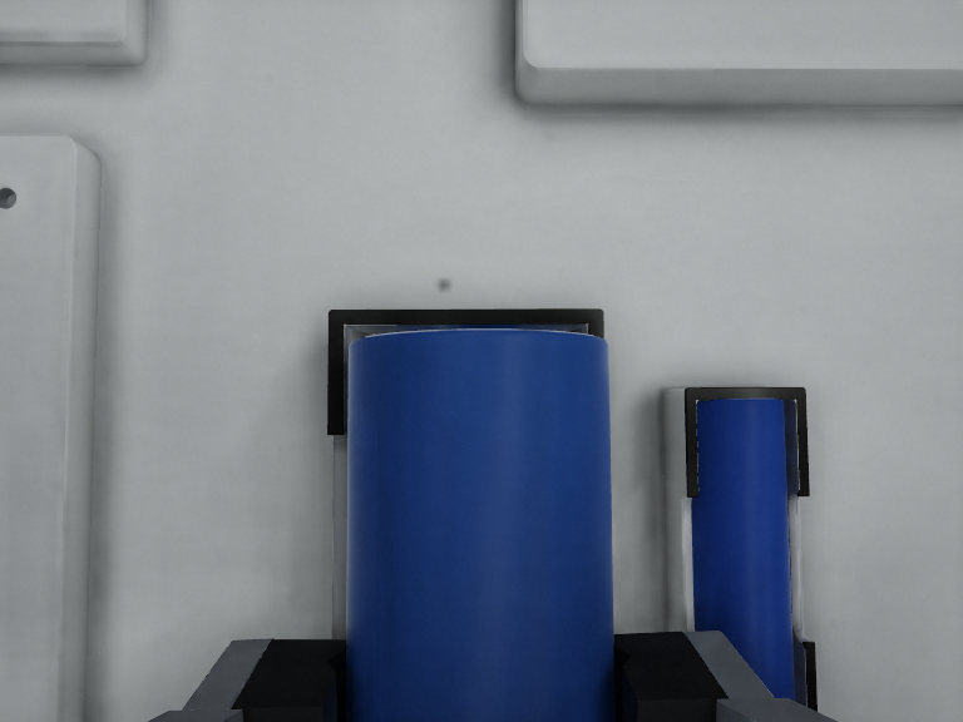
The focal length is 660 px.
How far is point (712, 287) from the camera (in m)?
0.114
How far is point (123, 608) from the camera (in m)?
0.109
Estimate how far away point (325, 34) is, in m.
0.115
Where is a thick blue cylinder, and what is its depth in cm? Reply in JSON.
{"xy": [484, 435], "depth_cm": 6.9}
